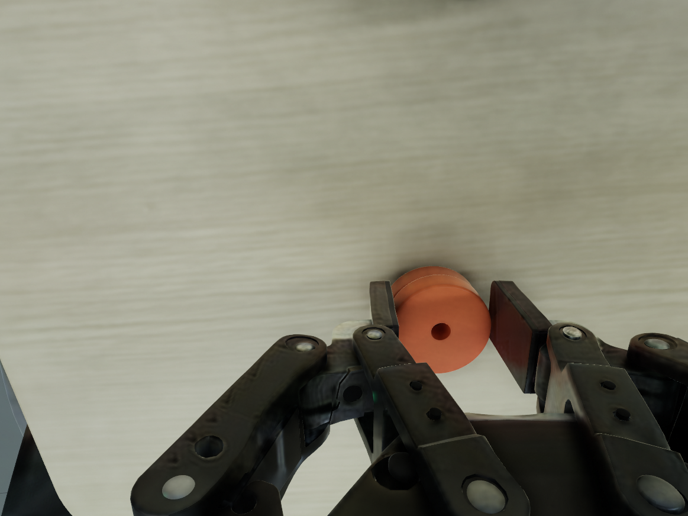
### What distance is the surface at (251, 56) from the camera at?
14.9 cm.

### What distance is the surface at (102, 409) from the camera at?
20.8 cm.

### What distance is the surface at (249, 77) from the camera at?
15.1 cm.

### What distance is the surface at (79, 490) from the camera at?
22.8 cm.

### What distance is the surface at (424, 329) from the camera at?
16.5 cm.

